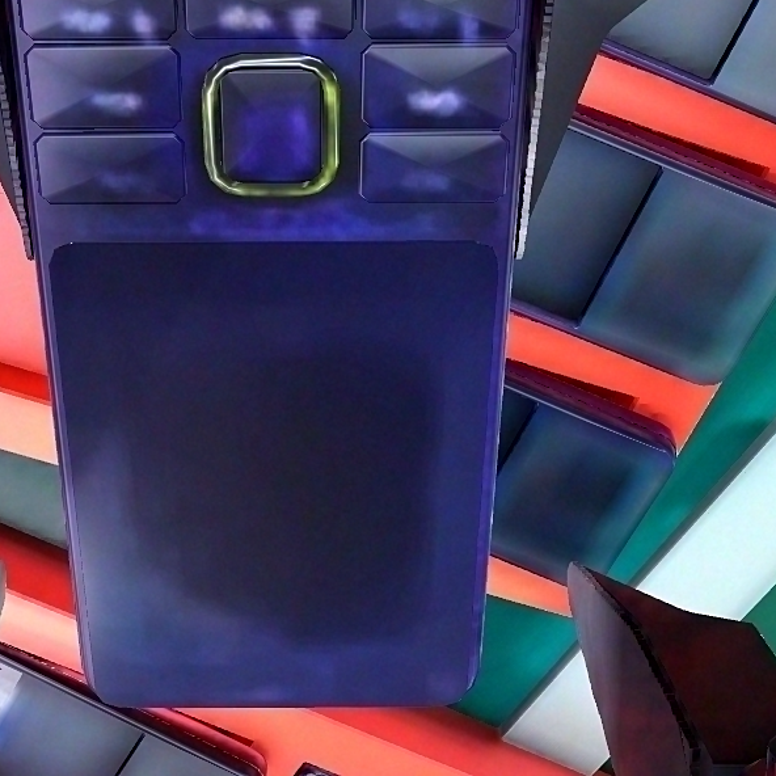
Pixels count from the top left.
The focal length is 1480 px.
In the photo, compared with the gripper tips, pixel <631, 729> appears lower.
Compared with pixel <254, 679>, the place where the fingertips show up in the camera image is higher.
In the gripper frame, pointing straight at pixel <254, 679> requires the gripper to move down.
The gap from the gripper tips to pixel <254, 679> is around 1.1 inches.
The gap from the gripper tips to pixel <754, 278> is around 8.3 inches.
